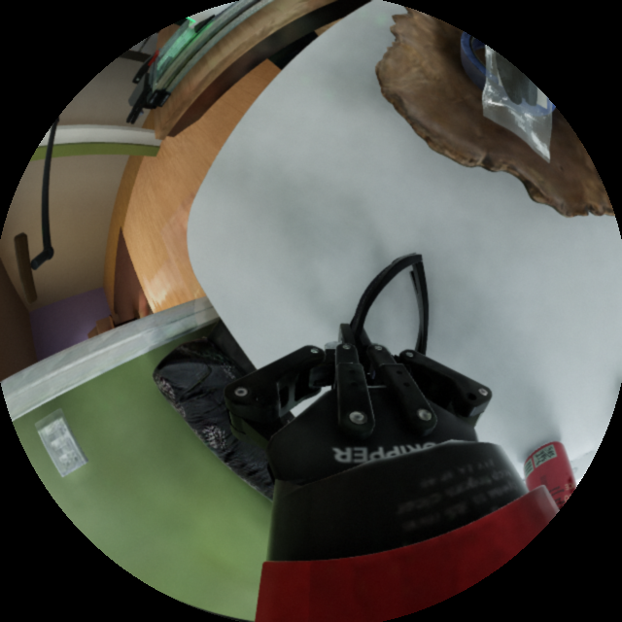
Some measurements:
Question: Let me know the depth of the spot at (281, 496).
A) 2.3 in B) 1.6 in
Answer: B

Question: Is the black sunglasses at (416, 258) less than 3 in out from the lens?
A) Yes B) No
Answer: B

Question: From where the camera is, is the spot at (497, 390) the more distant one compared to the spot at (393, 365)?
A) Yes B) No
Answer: A

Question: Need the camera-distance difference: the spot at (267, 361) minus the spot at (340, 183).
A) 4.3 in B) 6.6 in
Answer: A

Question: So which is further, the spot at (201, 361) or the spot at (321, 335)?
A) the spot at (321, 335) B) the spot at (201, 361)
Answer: B

